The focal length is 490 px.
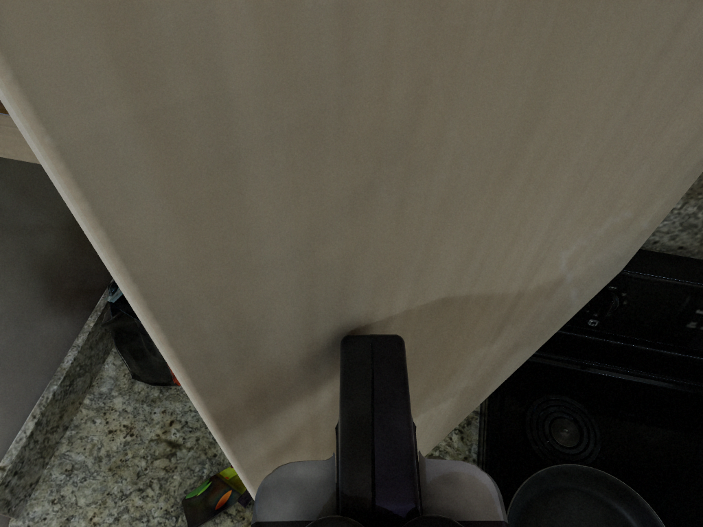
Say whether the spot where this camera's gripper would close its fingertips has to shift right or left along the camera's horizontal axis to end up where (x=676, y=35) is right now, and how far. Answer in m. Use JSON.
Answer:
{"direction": "right", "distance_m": 0.073}

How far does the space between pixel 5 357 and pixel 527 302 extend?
34.13 inches

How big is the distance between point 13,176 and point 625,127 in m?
0.85

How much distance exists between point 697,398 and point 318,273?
118.7cm

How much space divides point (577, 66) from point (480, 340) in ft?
0.46

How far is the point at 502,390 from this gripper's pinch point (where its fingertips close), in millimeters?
956

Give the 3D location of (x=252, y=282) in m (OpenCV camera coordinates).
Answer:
(-0.013, 0.002, 0.065)

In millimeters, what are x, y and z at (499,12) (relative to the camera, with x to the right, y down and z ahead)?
(19, -32, 62)

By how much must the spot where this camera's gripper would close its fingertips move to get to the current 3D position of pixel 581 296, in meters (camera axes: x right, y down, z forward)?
(0.179, 0.004, 0.286)

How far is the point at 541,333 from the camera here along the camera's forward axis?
0.37 m

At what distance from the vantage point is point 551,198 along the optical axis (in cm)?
13.7

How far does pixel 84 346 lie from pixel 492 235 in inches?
40.40

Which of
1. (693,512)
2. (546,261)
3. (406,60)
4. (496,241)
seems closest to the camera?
(406,60)

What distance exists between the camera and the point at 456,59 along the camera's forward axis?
0.206 ft

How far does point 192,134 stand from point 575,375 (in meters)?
1.11

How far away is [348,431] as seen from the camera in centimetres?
7.8

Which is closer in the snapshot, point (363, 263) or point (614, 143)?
point (363, 263)

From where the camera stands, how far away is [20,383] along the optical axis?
0.84 meters

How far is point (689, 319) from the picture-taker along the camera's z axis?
84.6cm

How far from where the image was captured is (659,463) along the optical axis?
0.91 m

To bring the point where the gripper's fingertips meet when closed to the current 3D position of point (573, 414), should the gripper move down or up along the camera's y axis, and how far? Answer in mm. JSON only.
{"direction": "down", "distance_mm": 271}

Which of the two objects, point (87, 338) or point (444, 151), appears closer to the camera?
point (444, 151)

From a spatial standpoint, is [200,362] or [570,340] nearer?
[200,362]

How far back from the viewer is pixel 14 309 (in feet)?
2.60

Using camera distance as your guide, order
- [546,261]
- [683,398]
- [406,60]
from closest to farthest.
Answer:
[406,60]
[546,261]
[683,398]

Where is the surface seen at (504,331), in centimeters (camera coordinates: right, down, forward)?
(7.6, 3.4, 24.1)

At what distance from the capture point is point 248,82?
0.143 feet
